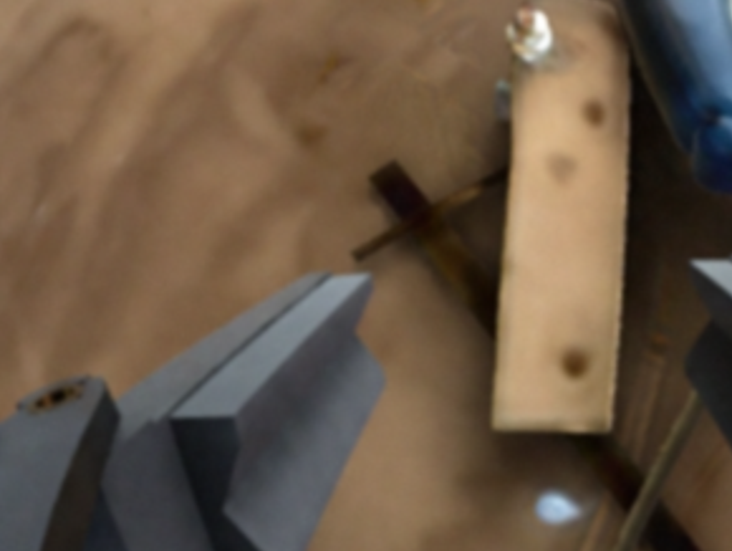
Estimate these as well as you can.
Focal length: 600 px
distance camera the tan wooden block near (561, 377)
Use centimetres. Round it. That's 15 centimetres.
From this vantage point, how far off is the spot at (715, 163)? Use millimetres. About 144 millimetres from the camera.
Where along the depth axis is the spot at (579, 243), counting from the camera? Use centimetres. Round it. I'd estimate 16 centimetres.
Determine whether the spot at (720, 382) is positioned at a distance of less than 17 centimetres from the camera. Yes.
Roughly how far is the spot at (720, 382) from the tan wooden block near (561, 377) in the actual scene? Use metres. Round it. Roughly 0.08 metres.
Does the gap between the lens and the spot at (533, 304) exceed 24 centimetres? No.
